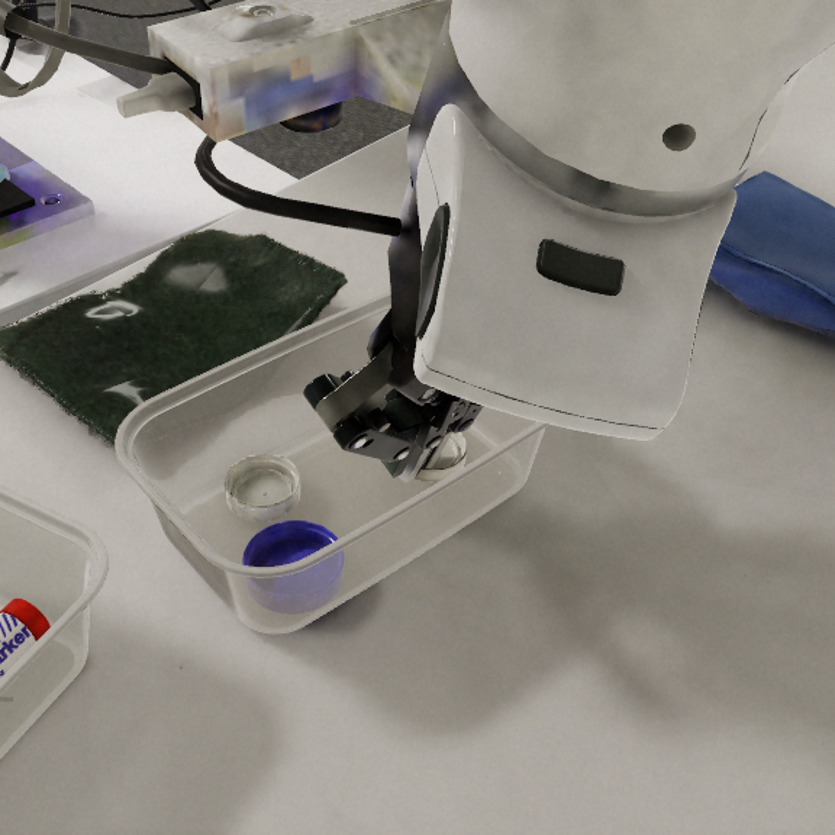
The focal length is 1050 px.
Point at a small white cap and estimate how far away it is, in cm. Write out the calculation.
Position in the image: (248, 487)
Edge pixels: (225, 487), (300, 487)
Span in pixels = 300 - 225 = 75 px
Physical span: about 3.2 cm
Distance = focal length * physical span / span in pixels = 1050 * 3.2 / 75 = 44.8 cm
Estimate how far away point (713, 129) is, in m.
0.234
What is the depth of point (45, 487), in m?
0.455
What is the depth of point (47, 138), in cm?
100.4
